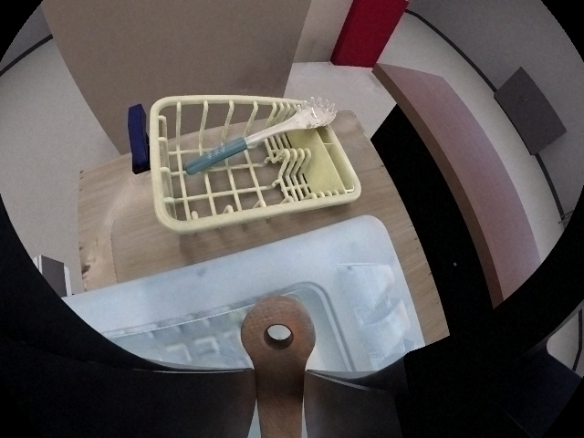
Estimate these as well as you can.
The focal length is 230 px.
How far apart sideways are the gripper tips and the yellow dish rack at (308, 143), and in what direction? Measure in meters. right: 0.024m
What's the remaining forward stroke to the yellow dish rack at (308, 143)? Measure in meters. roughly 0.177m
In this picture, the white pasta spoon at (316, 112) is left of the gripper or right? right
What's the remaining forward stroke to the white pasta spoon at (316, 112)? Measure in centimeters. roughly 17.3cm
